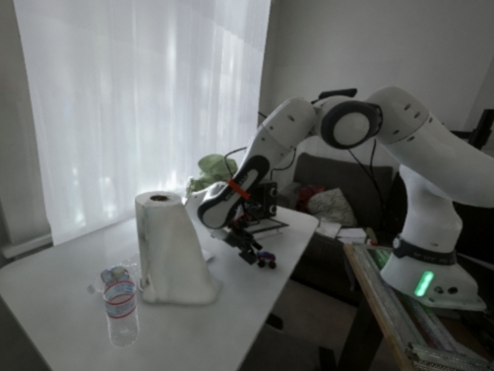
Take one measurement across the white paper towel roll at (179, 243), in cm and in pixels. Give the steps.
True size ≈ 31.2 cm
Edge pixels: (175, 194), (184, 304)
Apparent size = √((184 - 175)² + (304 - 194)²) = 110 px
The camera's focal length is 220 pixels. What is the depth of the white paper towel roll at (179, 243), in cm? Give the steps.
Depth = focal length · true size / apparent size = 220 · 31.2 / 110 = 62.4 cm
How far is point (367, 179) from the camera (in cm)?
197.8
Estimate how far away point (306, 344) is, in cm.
131.7
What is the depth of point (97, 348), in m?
0.500
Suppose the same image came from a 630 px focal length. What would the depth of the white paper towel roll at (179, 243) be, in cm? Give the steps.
Depth = focal length · true size / apparent size = 630 · 31.2 / 110 = 178.7 cm
